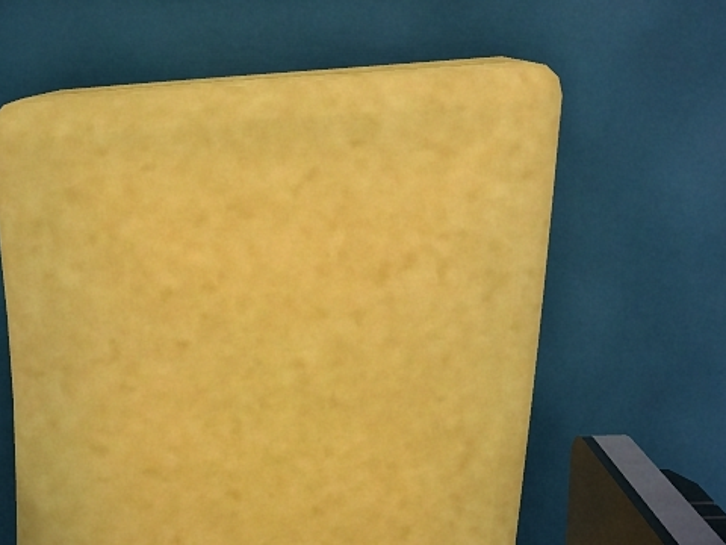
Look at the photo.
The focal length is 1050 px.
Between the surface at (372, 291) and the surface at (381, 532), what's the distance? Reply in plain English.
About 3.5 centimetres.

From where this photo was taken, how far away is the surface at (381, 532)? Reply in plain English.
The surface at (381, 532) sits about 14.9 centimetres away.

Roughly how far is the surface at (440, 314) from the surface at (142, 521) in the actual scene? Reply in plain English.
I'd say 5.1 centimetres.

